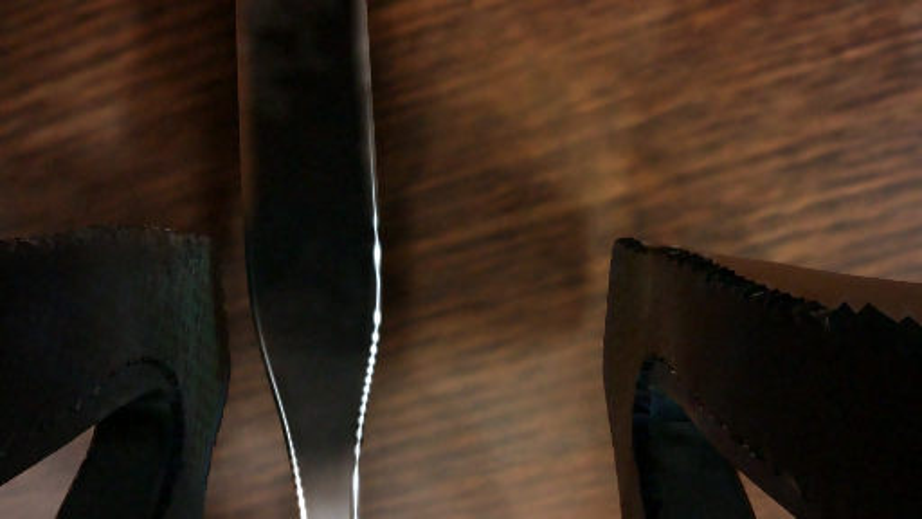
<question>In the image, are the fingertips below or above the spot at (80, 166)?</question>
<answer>The fingertips appear below the spot at (80, 166) in the image.</answer>
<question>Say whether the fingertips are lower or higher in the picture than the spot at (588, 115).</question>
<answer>In the picture, the fingertips appear lower than the spot at (588, 115).</answer>
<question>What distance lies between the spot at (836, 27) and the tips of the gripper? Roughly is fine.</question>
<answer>The gap is 0.04 metres.</answer>
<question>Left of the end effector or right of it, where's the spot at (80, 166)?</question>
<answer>Left!</answer>
